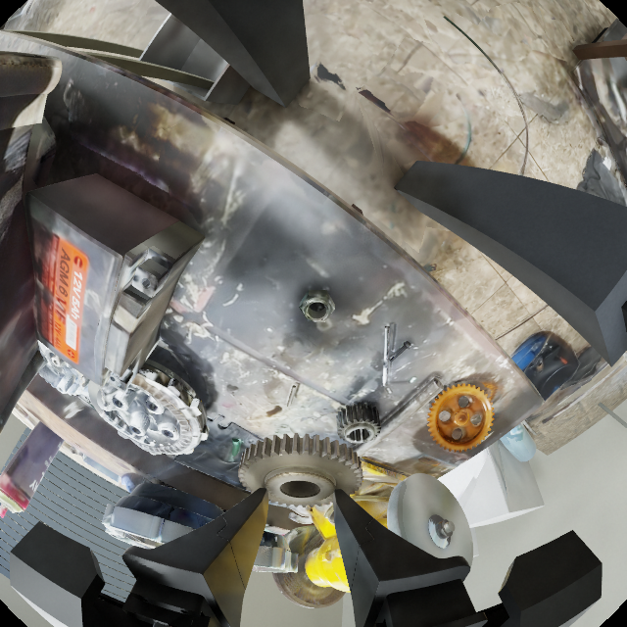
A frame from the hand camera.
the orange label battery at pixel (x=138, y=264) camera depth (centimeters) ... 12
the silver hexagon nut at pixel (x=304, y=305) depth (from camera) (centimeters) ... 19
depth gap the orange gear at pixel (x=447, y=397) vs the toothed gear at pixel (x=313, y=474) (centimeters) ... 11
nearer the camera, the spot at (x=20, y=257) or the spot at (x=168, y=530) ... spot at (x=20, y=257)
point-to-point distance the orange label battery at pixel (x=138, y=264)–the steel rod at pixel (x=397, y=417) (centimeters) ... 23
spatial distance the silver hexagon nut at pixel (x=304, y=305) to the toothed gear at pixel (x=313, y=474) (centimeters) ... 10
